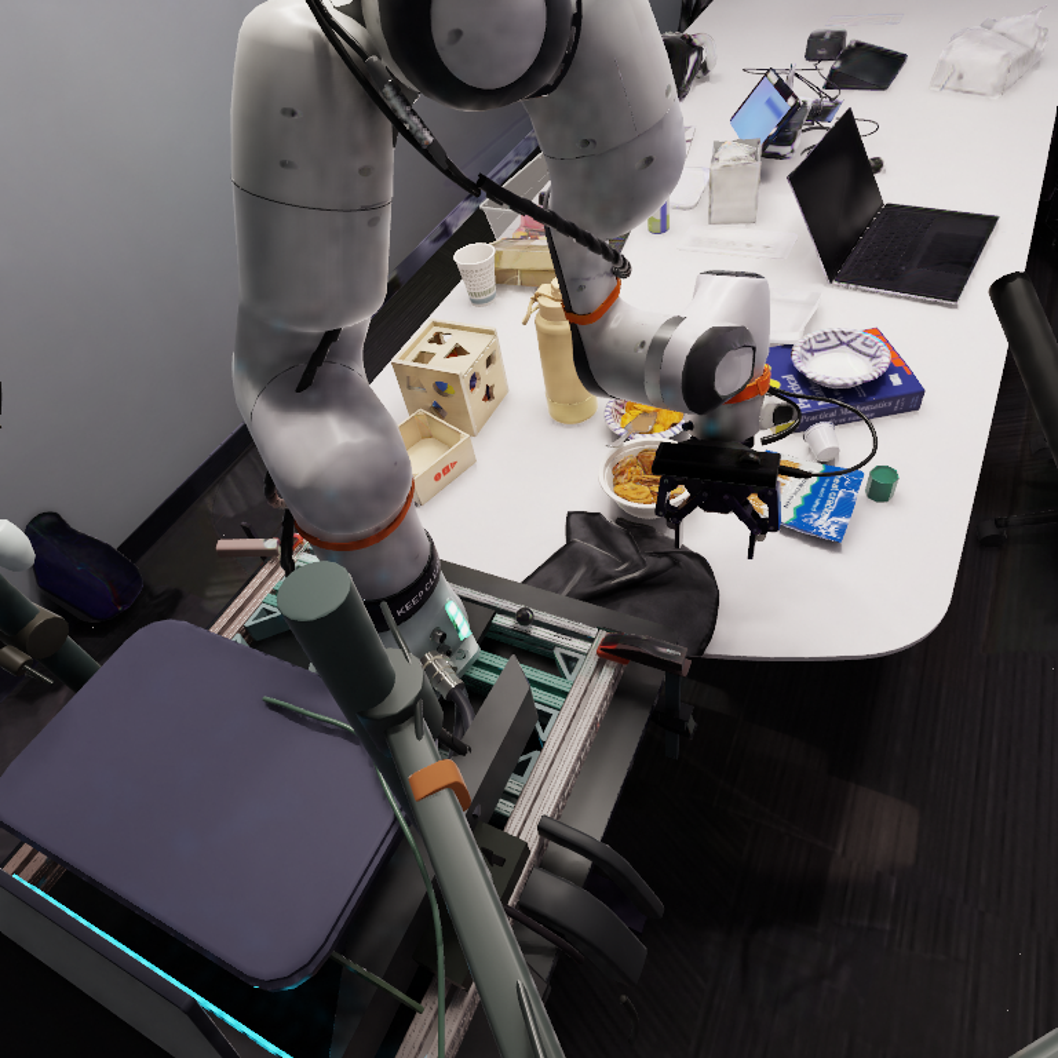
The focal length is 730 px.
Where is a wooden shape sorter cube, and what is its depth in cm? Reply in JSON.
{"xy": [473, 415], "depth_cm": 129.5}
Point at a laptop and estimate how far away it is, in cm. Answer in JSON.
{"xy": [915, 259], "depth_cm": 147.1}
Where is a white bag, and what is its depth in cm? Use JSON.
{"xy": [998, 62], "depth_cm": 191.0}
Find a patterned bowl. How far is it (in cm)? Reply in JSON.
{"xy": [863, 362], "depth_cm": 122.9}
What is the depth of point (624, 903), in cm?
137.9
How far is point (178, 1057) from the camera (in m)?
0.51
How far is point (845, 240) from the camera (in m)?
1.51
